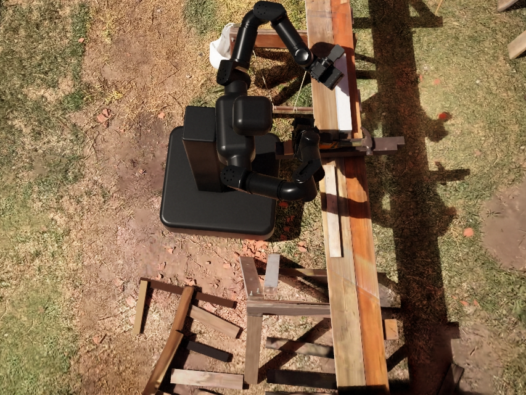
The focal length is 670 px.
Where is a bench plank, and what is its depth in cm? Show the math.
Pixel: (343, 340)
Edge pixels: (327, 277), (355, 275)
Span in the image = √((355 - 327)² + (277 - 275)²) = 28 px
Physical span ≈ 12.4 cm
Depth = focal length · physical span / span in the image = 670 · 12.4 / 28 = 296.7 cm
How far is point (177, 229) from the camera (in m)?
3.606
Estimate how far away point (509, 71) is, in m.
3.929
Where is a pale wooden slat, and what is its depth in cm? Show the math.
Pixel: (329, 170)
Edge pixels: (328, 164), (335, 257)
Span in the image = √((335 - 328)² + (257 - 164)²) = 93 px
Physical span ≈ 43.7 cm
Depth = focal length · physical span / span in the image = 670 · 43.7 / 93 = 314.8 cm
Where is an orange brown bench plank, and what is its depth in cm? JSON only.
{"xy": [370, 326], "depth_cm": 294.6}
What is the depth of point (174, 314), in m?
3.679
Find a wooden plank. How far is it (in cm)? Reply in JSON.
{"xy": [520, 43], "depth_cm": 386.4}
